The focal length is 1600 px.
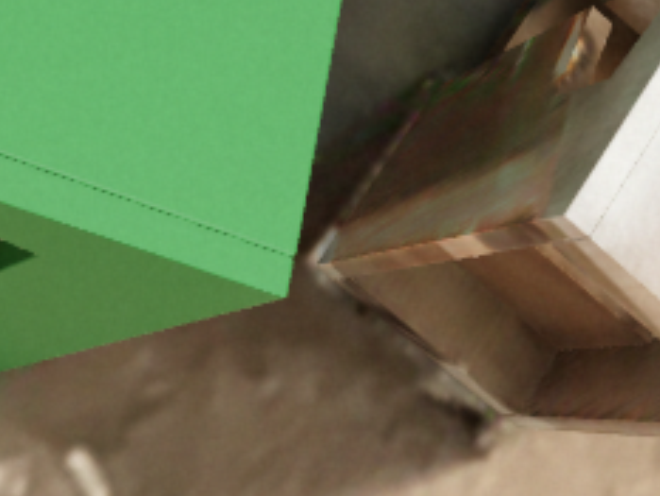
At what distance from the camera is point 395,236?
1.571ft

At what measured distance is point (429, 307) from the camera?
533mm

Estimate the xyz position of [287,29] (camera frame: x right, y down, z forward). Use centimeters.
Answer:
(-0.9, -4.8, 35.0)

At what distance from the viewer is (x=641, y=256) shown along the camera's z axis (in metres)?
0.384

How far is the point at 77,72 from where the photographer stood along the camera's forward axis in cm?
32.2

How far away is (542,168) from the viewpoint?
0.411 m

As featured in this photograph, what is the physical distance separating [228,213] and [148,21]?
4.4 centimetres

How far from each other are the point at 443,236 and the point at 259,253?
11.2 cm

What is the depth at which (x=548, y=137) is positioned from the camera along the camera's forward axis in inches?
16.67

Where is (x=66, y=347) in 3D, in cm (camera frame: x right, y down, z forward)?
(-7.0, 2.6, 42.1)

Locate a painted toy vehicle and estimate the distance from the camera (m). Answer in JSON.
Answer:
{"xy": [7, 32], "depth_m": 0.314}

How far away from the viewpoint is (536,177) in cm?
41.0

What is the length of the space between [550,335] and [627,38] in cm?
11.1

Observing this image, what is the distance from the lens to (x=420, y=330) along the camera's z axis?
531 millimetres

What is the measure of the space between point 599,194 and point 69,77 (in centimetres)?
13.2
